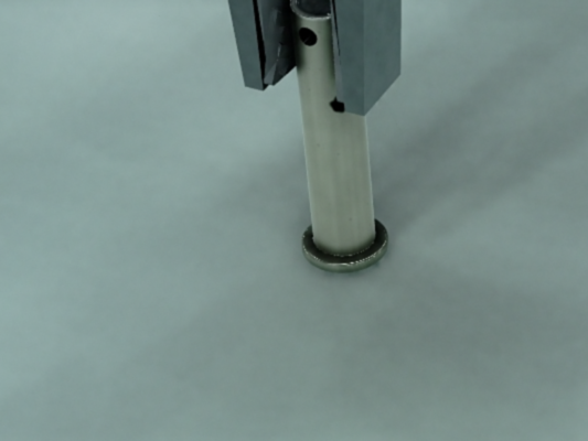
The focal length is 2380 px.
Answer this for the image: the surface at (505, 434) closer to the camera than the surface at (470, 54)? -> yes
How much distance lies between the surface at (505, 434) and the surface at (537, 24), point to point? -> 5.7 in
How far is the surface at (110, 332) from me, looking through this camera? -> 19.7 in
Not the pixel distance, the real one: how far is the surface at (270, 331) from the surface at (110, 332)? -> 1.3 in
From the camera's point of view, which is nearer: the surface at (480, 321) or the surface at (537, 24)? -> the surface at (480, 321)
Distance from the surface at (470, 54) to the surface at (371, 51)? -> 4.2 in
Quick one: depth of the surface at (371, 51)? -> 18.4 in
